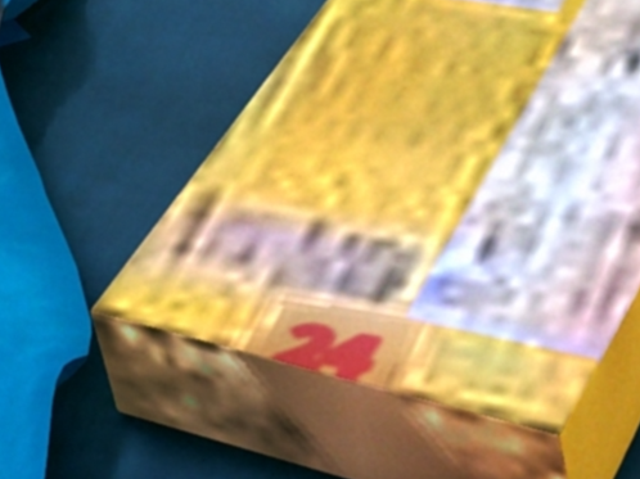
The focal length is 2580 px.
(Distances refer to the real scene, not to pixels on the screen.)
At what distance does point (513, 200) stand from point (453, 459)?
4.5 centimetres

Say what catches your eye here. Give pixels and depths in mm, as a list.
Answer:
- yellow small box (509, 217): 382 mm

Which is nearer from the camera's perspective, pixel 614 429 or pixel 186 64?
pixel 614 429

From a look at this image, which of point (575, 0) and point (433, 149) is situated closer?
point (433, 149)

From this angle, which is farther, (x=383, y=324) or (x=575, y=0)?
(x=575, y=0)

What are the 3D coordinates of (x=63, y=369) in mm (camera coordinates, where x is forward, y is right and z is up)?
(374, -37, -19)

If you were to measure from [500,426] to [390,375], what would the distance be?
0.059ft

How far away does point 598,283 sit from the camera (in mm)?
369

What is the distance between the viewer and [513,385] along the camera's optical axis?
354 millimetres

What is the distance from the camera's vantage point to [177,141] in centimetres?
43.9

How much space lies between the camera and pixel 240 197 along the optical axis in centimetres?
39.1

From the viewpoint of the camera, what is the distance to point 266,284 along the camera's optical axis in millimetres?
375

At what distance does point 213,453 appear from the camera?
382mm

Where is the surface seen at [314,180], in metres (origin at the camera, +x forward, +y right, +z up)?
(0.393, -0.001, 0.009)

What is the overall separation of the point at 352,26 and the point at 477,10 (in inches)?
0.81

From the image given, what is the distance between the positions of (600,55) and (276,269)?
6.9 centimetres

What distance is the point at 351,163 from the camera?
395 millimetres

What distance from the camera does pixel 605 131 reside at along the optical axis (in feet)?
1.30
